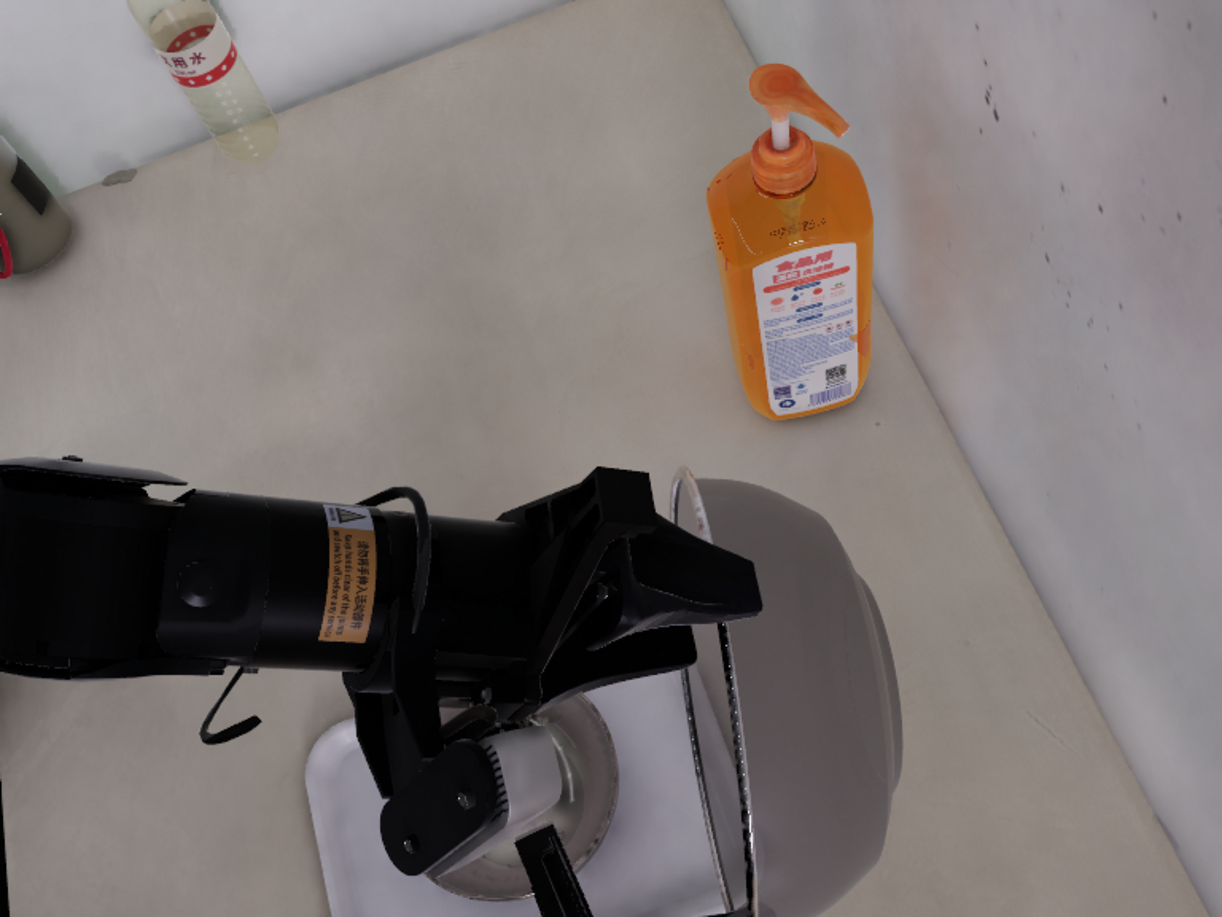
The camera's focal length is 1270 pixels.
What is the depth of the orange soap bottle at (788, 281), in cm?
76.4
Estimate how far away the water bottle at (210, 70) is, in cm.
102.7
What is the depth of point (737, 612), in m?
0.463
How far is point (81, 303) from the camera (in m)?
1.057
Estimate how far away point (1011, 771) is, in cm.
75.7
